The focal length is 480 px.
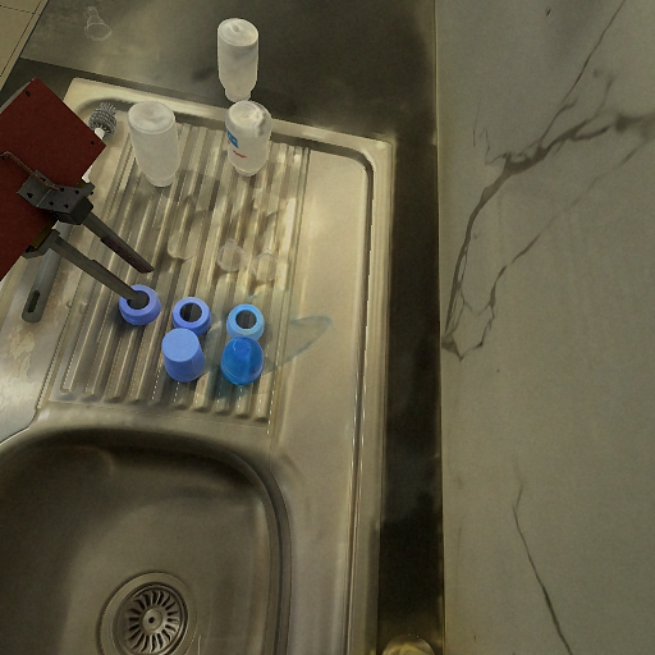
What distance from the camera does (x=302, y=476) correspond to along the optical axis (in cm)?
51.8

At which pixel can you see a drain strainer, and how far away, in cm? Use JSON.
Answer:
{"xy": [143, 626], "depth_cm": 61.1}

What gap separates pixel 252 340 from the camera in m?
0.512

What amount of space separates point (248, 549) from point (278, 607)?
169 millimetres

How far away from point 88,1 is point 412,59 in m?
0.518

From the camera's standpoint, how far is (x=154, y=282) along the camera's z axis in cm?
57.6

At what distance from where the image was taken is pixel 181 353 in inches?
18.99

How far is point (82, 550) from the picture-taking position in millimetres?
596

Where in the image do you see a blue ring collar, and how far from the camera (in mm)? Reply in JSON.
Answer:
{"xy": [136, 315], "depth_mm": 531}

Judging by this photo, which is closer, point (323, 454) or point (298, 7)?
point (323, 454)

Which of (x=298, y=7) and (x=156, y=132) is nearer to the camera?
(x=156, y=132)

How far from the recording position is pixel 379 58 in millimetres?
804

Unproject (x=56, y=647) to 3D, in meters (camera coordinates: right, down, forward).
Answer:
(-0.312, 0.370, 0.554)

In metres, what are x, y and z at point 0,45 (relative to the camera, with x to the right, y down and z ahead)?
(-1.200, -1.036, 1.762)

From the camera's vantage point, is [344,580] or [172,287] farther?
[172,287]

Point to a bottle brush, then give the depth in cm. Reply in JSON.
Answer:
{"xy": [41, 280], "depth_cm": 53.0}

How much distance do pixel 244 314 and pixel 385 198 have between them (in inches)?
10.52

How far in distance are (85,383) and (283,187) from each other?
1.175ft

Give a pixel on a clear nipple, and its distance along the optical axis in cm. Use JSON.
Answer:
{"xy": [96, 32], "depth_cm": 69.6}

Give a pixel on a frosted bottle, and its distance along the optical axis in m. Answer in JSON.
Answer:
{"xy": [238, 53], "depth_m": 0.621}

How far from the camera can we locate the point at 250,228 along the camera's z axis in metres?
0.629

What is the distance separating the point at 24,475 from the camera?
1.789ft
